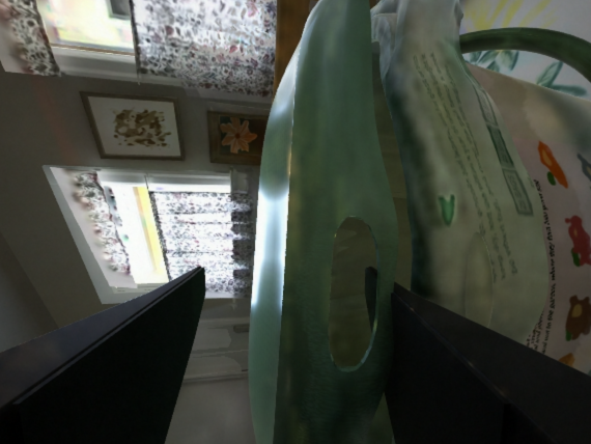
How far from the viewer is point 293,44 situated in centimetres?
75.5

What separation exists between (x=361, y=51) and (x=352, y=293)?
0.23m

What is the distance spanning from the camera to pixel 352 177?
3.17 inches

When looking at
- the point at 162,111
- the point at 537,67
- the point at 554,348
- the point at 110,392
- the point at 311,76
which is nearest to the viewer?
the point at 110,392

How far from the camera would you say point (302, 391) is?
0.08 m

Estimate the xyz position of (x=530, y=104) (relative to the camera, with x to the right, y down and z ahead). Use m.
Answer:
(0.135, -0.067, 0.148)

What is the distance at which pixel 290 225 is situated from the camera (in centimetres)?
8.6

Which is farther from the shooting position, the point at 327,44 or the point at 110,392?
the point at 327,44

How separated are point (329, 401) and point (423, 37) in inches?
5.67

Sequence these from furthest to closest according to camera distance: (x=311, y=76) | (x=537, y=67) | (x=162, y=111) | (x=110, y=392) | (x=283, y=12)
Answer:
(x=162, y=111) > (x=283, y=12) > (x=537, y=67) > (x=311, y=76) > (x=110, y=392)

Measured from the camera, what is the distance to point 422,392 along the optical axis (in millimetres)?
63

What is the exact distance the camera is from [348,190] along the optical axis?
3.14 inches

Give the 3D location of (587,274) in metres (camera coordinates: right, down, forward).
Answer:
(0.142, 0.025, 0.125)

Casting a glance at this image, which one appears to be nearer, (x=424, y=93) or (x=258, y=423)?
(x=424, y=93)

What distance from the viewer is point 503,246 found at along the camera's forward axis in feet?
0.31

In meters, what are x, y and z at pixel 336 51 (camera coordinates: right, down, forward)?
(0.015, -0.062, 0.095)

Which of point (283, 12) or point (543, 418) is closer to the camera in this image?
point (543, 418)

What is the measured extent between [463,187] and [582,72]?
0.410 ft

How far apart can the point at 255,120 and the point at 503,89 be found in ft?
4.84

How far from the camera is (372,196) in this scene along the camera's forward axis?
0.08m

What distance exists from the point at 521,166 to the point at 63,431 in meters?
0.16

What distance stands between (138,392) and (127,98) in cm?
164.9

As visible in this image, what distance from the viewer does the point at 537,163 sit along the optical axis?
131 mm
